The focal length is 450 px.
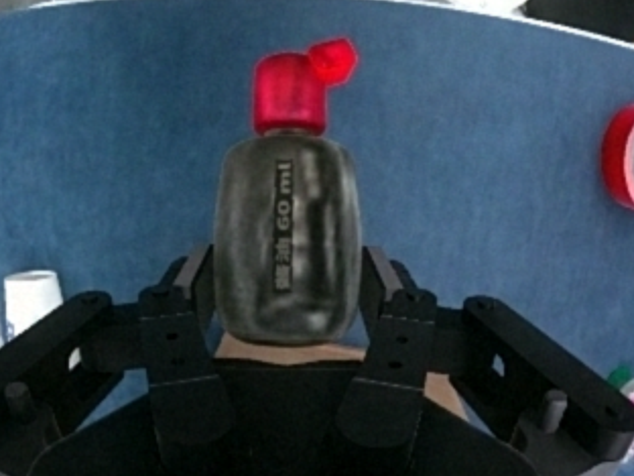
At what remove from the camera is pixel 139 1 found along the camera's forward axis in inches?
12.88

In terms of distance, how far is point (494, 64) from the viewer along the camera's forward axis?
0.34 m

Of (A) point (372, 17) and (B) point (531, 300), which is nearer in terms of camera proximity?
(A) point (372, 17)

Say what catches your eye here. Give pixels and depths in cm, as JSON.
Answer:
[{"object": "small bottle", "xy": [305, 300], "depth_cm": 13.8}]

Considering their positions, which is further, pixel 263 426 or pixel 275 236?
pixel 275 236

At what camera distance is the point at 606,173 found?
35.7 cm

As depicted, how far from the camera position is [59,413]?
85mm

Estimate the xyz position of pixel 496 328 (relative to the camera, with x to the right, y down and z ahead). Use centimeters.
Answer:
(4.3, 2.2, 10.0)

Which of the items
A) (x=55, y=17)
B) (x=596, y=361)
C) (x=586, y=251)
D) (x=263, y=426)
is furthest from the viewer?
(x=596, y=361)

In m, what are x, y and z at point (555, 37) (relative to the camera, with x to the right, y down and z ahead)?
(0.216, -0.173, 0.334)

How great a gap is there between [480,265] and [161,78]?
32.3 cm

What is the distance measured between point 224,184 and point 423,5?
11.04 inches

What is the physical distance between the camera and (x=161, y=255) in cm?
38.5

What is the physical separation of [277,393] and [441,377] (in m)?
0.34

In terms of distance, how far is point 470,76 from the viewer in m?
0.34

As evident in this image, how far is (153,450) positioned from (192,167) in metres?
0.33

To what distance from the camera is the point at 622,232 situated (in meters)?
0.38

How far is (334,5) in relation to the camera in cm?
33.1
